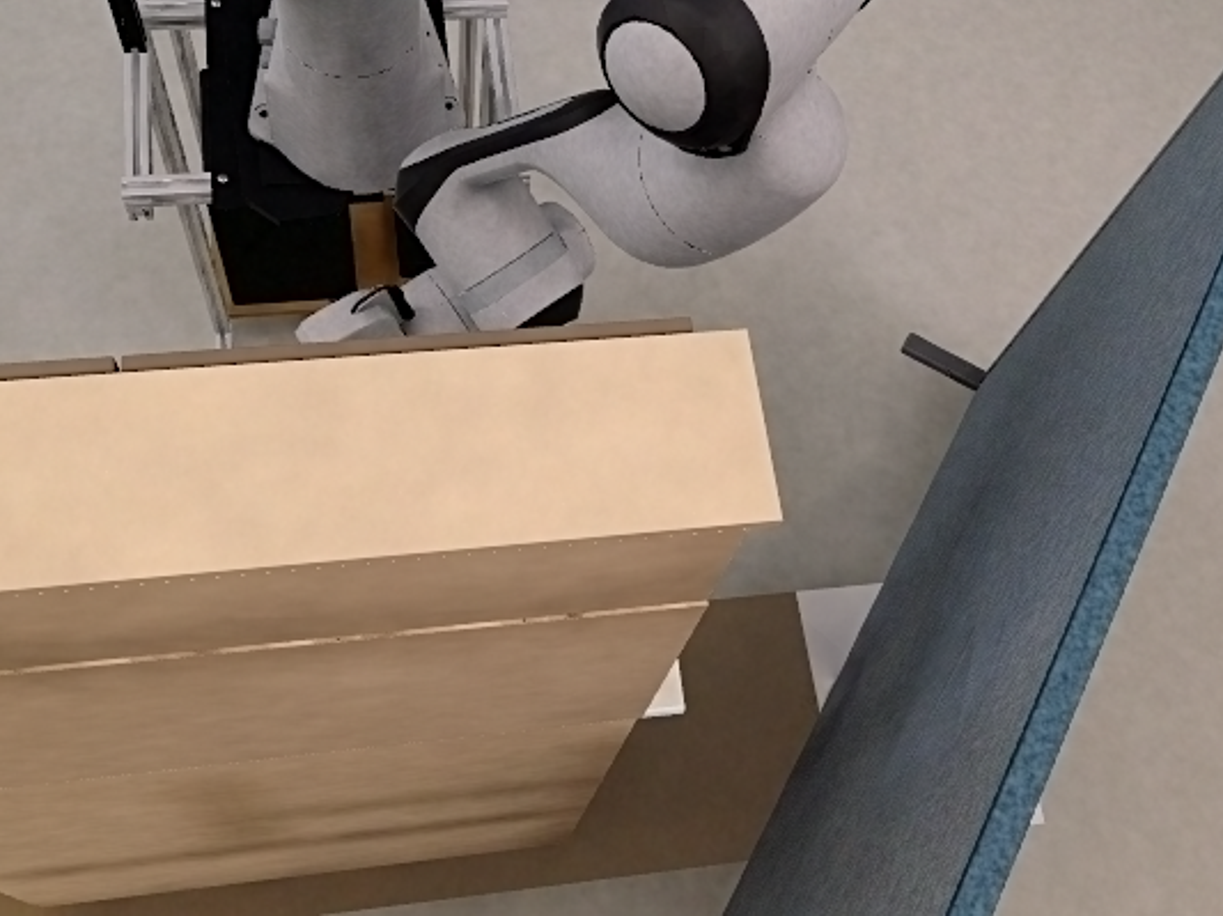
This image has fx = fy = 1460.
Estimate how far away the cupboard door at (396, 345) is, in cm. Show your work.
True size: about 29.2 cm
Edges: (121, 364), (692, 325)
Apparent size = sqrt((692 - 121)^2 + (364 - 325)^2) = 572 px
Distance from the camera = focal length * true size / apparent size = 1460 * 29.2 / 572 = 74.5 cm
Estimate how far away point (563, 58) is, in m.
2.196
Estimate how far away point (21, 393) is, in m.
0.719
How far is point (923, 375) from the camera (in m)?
2.055
